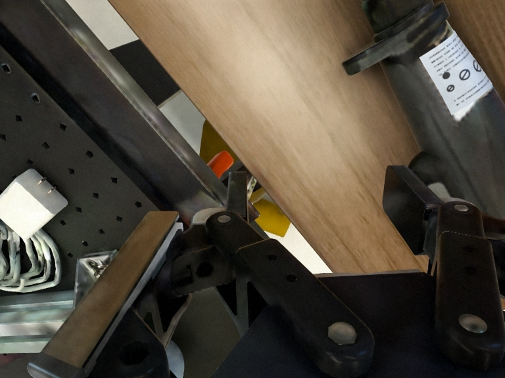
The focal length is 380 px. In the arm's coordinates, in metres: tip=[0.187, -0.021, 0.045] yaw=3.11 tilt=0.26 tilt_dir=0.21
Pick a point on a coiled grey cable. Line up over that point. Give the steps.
Coiled grey cable: pixel (4, 267)
Spot straight below the gripper: (325, 119)
Offset right in the picture ≈ -0.282 m
Offset up in the picture ≈ -0.149 m
Picture right, in the arm's axes = (cos(yaw), sin(yaw)) = (cos(3.11), sin(3.11)) = (-1.000, 0.032)
Picture up, in the arm's axes = (-sin(yaw), cos(yaw)) = (-0.032, -1.000)
Move = offset right · picture right + offset up · picture up = -0.282 · (-1.000, 0.032) + (-0.149) · (-0.032, -1.000) = (0.287, 0.140) m
Target = tip + move = (0.187, -0.021) + (0.287, 0.140) = (0.474, 0.119) m
Distance to move = √(0.287² + 0.140²) = 0.319 m
Lined up to begin with (within 0.02 m)? 0.319 ≥ 0.02, so no
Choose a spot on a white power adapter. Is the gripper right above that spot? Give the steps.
White power adapter: pixel (32, 200)
Spot straight below the gripper: (325, 119)
Offset right in the picture ≈ -0.209 m
Offset up in the picture ≈ -0.061 m
Picture right, in the arm's axes = (cos(yaw), sin(yaw)) = (cos(3.11), sin(3.11)) = (-1.000, 0.032)
Picture up, in the arm's axes = (-sin(yaw), cos(yaw)) = (-0.032, -1.000)
Move = offset right · picture right + offset up · picture up = -0.209 · (-1.000, 0.032) + (-0.061) · (-0.032, -1.000) = (0.211, 0.054) m
Target = tip + move = (0.187, -0.021) + (0.211, 0.054) = (0.398, 0.033) m
Distance to move = √(0.211² + 0.054²) = 0.218 m
Lined up (within 0.02 m)? 0.218 ≥ 0.02, so no
